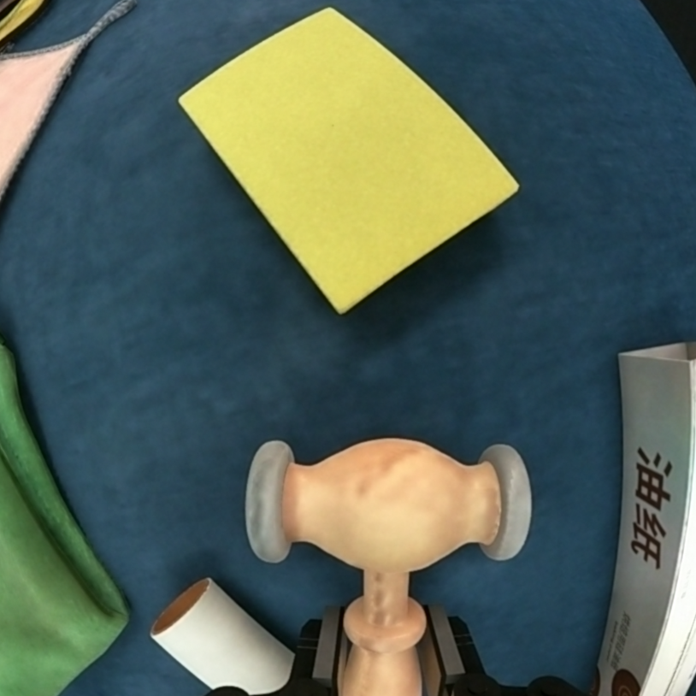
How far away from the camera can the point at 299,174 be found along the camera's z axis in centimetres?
10.2

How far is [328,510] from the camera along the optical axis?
82 millimetres

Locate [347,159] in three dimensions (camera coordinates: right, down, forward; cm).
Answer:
(-0.1, -5.5, 10.2)

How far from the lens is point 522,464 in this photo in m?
0.085

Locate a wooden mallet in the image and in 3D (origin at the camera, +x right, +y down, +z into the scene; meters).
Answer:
(359, 509), at (0.002, 0.036, 0.079)

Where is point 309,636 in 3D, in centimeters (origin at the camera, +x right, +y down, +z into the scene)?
(-1.3, 8.9, 9.3)

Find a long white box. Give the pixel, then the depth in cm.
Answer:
(694,390), 8.2 cm

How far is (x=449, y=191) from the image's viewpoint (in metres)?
0.100

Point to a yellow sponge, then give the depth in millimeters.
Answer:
(284, 111), 103 millimeters

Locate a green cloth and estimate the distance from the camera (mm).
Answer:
(34, 579), 105 mm

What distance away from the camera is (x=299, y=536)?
8.7cm

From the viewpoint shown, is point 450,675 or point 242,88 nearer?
point 450,675

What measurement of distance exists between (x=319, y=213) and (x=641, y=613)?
195 mm

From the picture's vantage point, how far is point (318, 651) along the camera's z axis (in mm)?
82

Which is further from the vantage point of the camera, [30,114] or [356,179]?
[30,114]

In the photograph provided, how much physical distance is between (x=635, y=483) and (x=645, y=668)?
87 millimetres

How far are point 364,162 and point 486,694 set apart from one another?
146mm

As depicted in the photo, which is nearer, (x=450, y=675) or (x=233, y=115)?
(x=450, y=675)

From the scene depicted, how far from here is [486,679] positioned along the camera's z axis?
0.065 metres

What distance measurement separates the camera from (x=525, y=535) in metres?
0.078

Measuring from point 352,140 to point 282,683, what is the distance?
188 mm
